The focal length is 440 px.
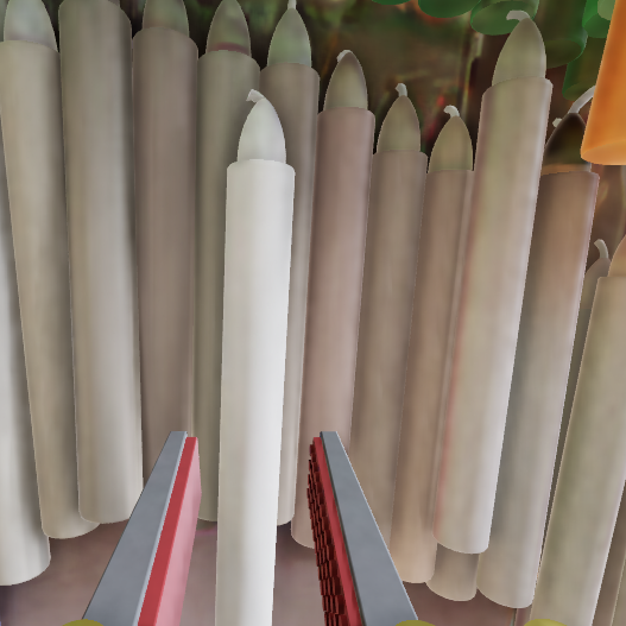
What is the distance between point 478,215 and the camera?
0.584 ft

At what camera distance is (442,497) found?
0.600 feet

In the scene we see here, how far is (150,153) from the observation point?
15.8 cm

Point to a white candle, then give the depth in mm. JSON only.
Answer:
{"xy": [593, 419], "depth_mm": 190}

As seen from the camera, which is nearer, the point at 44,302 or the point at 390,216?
the point at 44,302

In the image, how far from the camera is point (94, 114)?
14.9 cm

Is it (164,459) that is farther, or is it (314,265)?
(314,265)

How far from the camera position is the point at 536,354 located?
18.2 cm

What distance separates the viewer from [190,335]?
0.558 ft

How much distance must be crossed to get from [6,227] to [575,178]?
0.204m

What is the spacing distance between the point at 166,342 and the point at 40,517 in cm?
9.1

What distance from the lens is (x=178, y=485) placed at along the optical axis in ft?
0.317

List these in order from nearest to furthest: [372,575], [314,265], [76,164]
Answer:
[372,575]
[76,164]
[314,265]

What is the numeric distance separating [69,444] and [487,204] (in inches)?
7.06

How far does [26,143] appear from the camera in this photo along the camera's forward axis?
0.484ft

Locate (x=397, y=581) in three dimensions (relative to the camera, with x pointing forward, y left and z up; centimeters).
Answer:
(7.6, -1.5, -4.8)

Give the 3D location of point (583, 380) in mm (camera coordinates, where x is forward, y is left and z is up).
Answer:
(196, -110, -30)

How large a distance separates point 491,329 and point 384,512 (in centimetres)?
8.8
